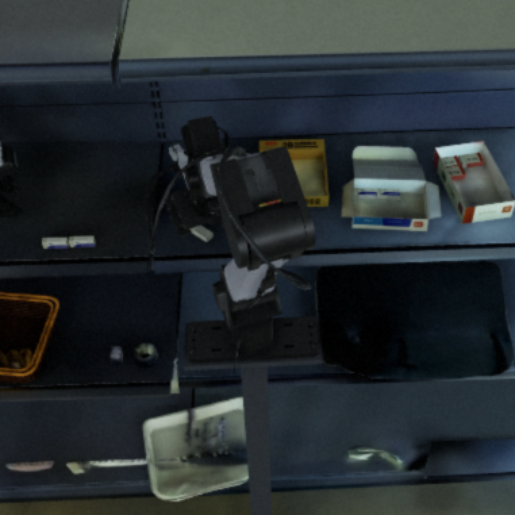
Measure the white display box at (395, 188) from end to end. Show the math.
Physical size ≈ 17.3 cm
Edge pixels: (343, 186), (439, 190)
Apparent size = sqrt((439 - 343)^2 + (190 - 186)^2) = 96 px
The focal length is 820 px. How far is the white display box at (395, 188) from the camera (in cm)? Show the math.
Depth = focal length * physical size / apparent size = 820 * 17.3 / 96 = 147.8 cm
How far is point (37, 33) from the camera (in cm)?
114.3
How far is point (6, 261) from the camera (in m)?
1.383
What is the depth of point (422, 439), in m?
2.024
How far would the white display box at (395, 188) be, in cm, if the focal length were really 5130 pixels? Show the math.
Depth = focal length * physical size / apparent size = 5130 * 17.3 / 96 = 924.5 cm
